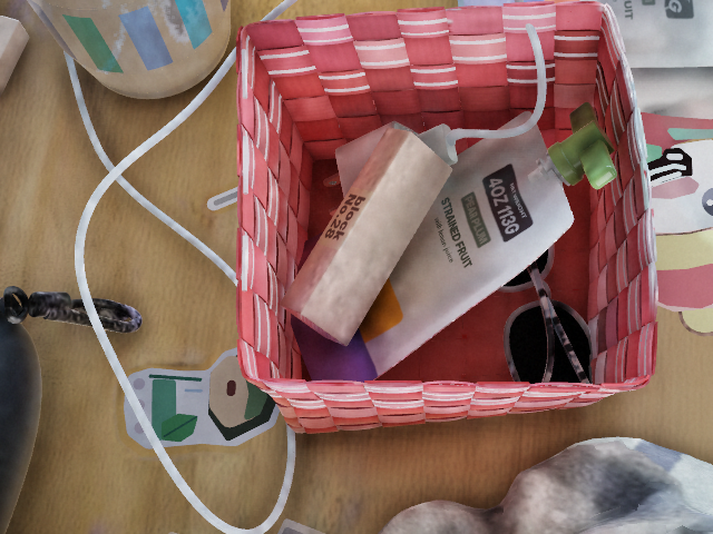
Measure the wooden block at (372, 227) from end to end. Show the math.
True size: about 7.7 cm
Edges: (311, 328), (424, 143)
Apparent size = sqrt((424 - 311)^2 + (328 - 143)^2) = 217 px
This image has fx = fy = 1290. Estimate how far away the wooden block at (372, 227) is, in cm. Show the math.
Depth = focal length * true size / apparent size = 1290 * 7.7 / 217 = 45.8 cm
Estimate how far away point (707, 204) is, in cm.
49.9
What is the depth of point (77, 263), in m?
0.43
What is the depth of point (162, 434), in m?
0.49
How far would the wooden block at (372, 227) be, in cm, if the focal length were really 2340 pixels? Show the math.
Depth = focal length * true size / apparent size = 2340 * 7.7 / 217 = 83.0 cm
